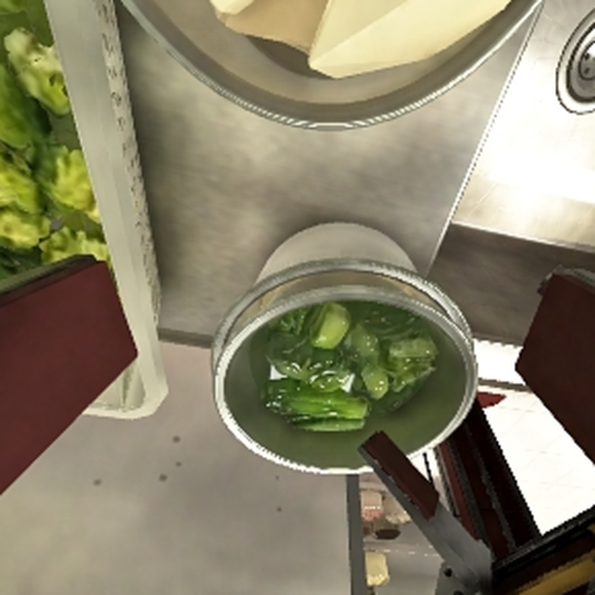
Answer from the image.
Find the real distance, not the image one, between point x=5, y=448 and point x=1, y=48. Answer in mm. roughly 256 mm
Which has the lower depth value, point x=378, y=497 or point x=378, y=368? point x=378, y=368
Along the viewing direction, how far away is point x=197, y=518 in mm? roughly 379 mm
